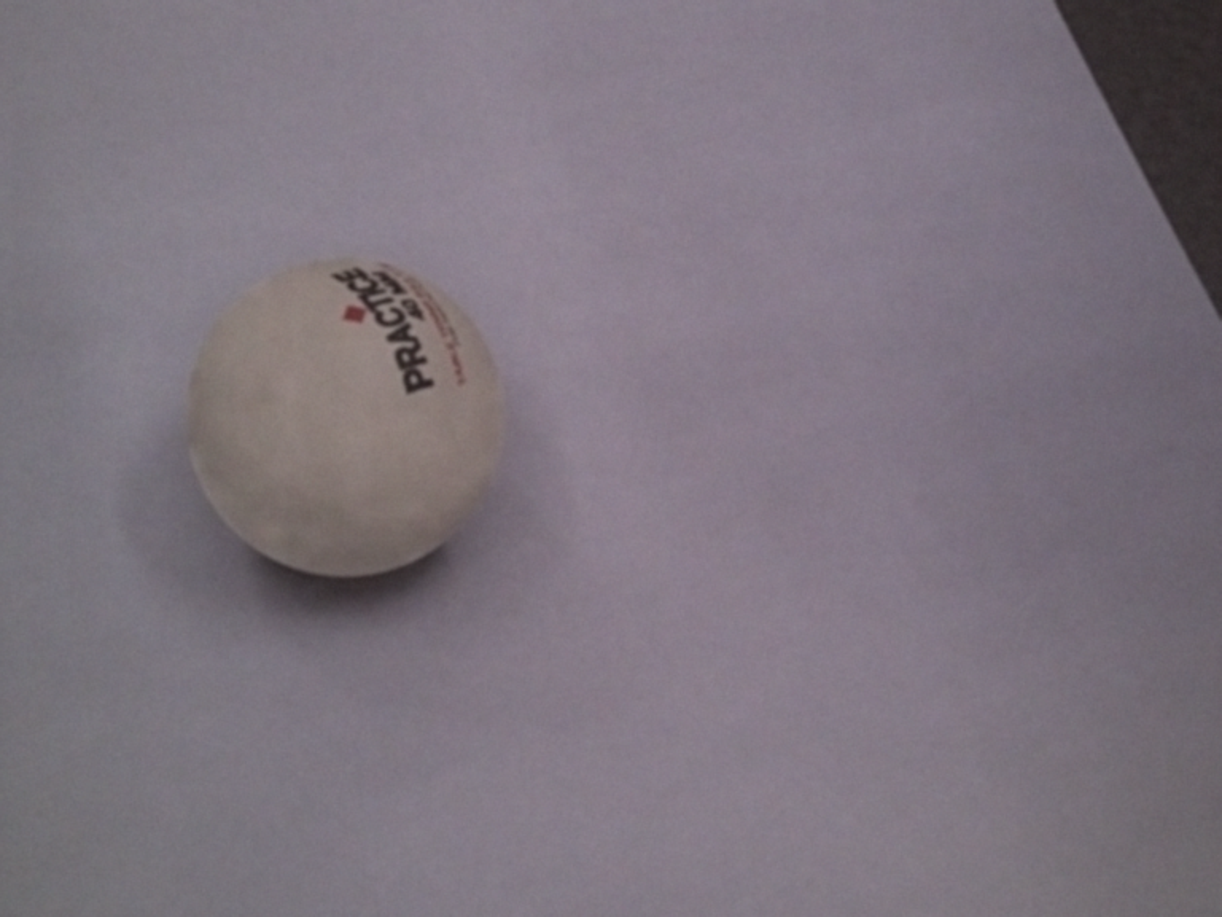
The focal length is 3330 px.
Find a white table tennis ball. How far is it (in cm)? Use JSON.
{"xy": [326, 464], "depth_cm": 40.1}
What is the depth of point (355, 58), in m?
0.506
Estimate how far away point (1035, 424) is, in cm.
45.6
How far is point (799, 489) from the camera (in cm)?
44.4
